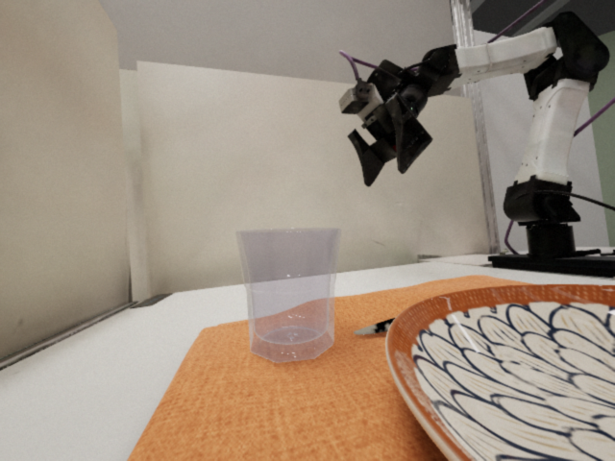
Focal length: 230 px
distance from camera to the spot at pixel (568, 227) (cm)	41.1
distance from camera to the silver table knife at pixel (381, 328) (cm)	19.2
the translucent drinking cup at pixel (302, 296) depth value (cm)	15.5
Distance (the translucent drinking cup at pixel (302, 296), the silver table knife at pixel (381, 328)) (cm)	8.4
true distance the spot at pixel (118, 346) to the spot at pixel (122, 418) (cm)	13.7
the spot at pixel (476, 86) vs the spot at pixel (537, 444) farther	spot at pixel (476, 86)
farther from viewpoint the spot at pixel (122, 418) vs the spot at pixel (118, 346)	spot at pixel (118, 346)
distance camera to the spot at pixel (41, 417) (cm)	13.3
